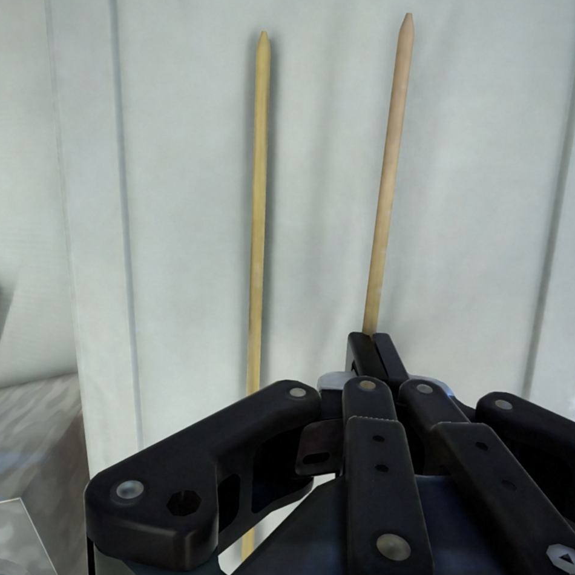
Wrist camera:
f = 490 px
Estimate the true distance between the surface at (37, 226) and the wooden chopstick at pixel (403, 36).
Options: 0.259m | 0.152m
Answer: 0.259m
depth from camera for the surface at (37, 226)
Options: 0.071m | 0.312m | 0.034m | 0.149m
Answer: 0.312m
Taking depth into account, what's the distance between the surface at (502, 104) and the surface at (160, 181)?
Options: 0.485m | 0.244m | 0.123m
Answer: 0.123m
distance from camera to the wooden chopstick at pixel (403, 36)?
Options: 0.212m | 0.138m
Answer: 0.138m
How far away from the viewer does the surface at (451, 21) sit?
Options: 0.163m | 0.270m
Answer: 0.163m
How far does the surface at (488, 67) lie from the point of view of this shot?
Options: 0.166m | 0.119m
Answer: 0.166m
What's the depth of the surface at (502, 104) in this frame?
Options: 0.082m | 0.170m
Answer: 0.170m
